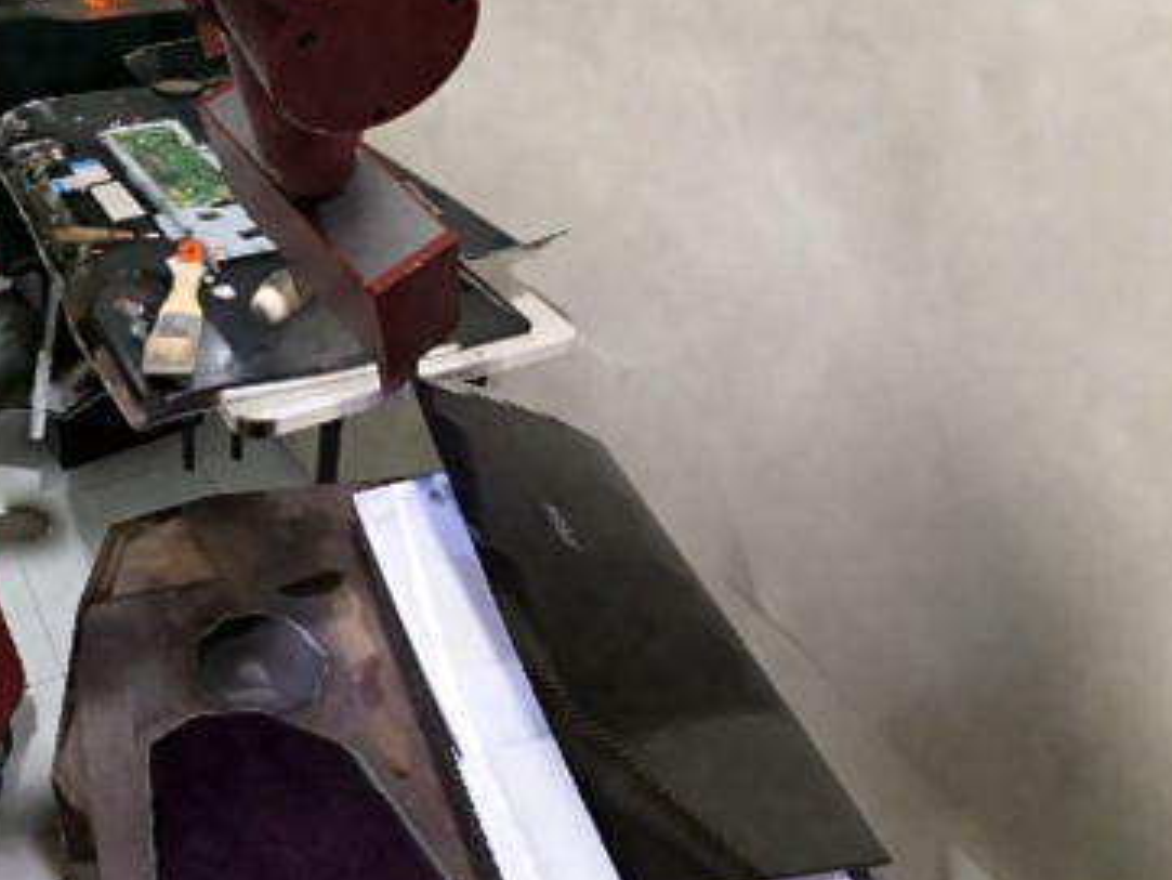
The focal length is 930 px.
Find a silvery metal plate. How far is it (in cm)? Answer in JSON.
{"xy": [225, 222], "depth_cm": 87.1}
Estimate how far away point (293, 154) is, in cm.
33.7
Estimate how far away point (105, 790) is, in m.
0.577
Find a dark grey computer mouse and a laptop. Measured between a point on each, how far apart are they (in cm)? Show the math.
Dark grey computer mouse: at (290, 664), depth: about 66.7 cm
Laptop: at (586, 790), depth: about 45.5 cm
Offset across the image: about 20.0 cm
Depth offset = 66.7 - 45.5 = 21.2 cm
Straight-line distance = sqrt(offset across the image^2 + depth offset^2) = sqrt(20.0^2 + 21.2^2) = 29.1 cm
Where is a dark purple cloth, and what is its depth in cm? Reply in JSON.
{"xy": [241, 839], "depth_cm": 53.7}
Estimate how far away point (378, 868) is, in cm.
54.4
